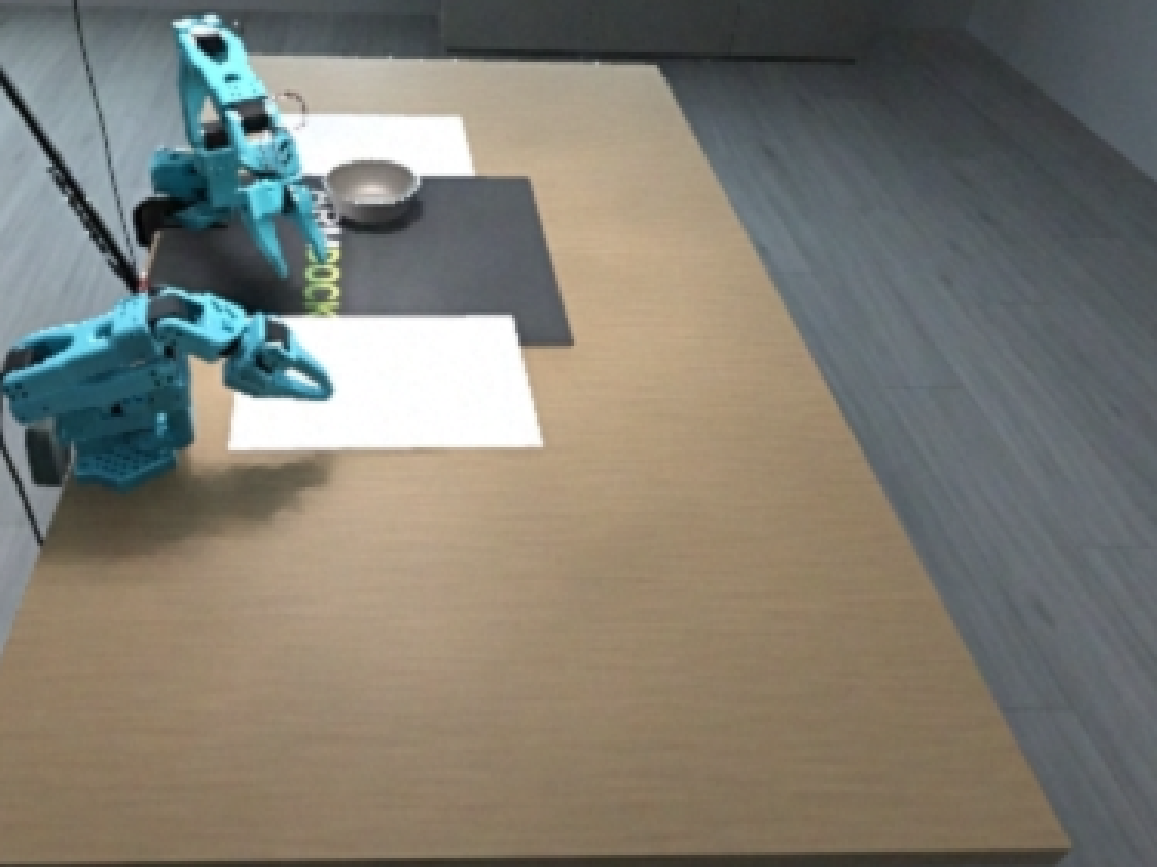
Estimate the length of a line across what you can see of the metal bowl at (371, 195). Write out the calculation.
True span ≈ 11.6 cm
Edges: (327, 189), (416, 189)
Apparent span = 416 − 327 = 89 px
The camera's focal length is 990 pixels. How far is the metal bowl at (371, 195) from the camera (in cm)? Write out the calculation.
Depth = focal length × true span / apparent span = 990 × 11.6 / 89 = 129.0 cm
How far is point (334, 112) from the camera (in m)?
1.523
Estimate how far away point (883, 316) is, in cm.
244.8
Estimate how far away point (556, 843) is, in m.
0.650
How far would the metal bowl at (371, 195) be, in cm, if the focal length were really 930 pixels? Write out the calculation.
Depth = focal length × true span / apparent span = 930 × 11.6 / 89 = 121.2 cm
